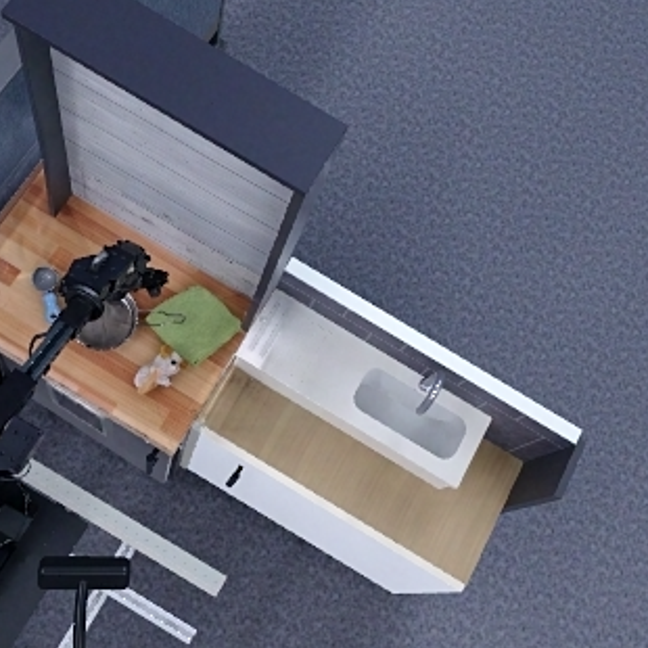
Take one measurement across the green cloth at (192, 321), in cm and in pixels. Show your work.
True size ≈ 10.2 cm
Edges: (169, 299), (219, 348)
Apparent size = sqrt((219 - 169)^2 + (348 - 299)^2) = 70 px
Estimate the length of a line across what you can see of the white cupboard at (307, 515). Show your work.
True size ≈ 45.7 cm
Edges: (195, 447), (436, 593)
Apparent size = sqrt((436 - 195)^2 + (593 - 447)^2) = 282 px
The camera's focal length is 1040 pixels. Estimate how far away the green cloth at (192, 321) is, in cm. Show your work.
Depth = focal length * true size / apparent size = 1040 * 10.2 / 70 = 151.5 cm
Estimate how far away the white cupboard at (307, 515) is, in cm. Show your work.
Depth = focal length * true size / apparent size = 1040 * 45.7 / 282 = 168.5 cm
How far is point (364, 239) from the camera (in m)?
2.25
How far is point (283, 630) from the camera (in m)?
1.94
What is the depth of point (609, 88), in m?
2.50
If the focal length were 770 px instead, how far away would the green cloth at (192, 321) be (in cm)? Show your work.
Depth = focal length * true size / apparent size = 770 * 10.2 / 70 = 112.2 cm
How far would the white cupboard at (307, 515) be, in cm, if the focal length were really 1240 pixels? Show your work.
Depth = focal length * true size / apparent size = 1240 * 45.7 / 282 = 201.0 cm
